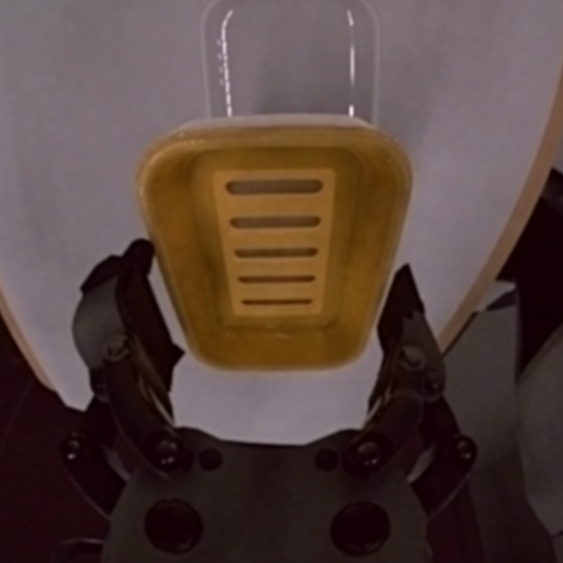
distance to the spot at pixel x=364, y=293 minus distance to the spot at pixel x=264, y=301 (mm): -34
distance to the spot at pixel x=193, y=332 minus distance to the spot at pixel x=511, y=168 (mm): -41
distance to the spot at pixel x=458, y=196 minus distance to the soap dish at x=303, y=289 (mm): 47
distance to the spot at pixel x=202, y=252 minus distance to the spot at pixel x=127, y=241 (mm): -84
